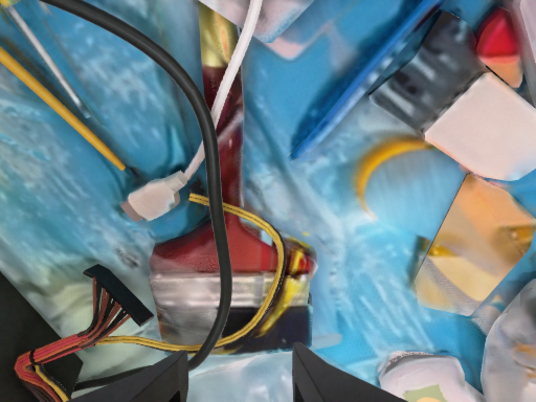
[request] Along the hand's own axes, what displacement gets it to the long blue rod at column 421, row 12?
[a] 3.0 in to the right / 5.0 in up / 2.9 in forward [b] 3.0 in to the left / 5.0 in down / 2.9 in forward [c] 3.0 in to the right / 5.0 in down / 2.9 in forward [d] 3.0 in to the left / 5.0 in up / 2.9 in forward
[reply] a
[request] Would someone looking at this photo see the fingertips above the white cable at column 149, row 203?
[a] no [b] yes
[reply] a
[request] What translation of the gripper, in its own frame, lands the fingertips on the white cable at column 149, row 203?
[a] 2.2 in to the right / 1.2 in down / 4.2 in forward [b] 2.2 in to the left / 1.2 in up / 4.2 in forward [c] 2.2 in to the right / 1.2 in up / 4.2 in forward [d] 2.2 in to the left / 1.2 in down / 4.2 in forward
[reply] b
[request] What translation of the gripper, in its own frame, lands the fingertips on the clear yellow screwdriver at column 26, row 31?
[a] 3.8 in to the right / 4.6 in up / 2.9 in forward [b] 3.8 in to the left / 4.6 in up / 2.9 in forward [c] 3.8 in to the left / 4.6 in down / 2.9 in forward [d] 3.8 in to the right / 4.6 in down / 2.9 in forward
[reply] b
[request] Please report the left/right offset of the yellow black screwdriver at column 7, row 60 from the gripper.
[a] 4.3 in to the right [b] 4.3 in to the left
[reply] b
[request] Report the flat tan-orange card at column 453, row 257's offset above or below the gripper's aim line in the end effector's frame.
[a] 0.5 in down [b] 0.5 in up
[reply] a
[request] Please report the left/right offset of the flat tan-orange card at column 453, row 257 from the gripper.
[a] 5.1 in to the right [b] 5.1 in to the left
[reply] a
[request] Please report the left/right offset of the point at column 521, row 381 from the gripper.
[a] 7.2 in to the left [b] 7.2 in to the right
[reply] b
